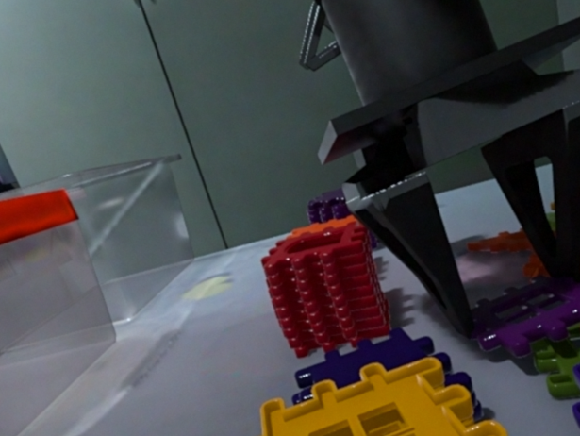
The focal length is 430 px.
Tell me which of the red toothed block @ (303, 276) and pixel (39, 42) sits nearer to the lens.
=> I'd say the red toothed block @ (303, 276).
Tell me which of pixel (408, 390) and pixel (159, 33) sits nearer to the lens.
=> I'd say pixel (408, 390).
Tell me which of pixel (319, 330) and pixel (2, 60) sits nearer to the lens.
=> I'd say pixel (319, 330).
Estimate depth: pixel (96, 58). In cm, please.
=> 90.9 cm, roughly.
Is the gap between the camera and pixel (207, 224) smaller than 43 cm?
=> no
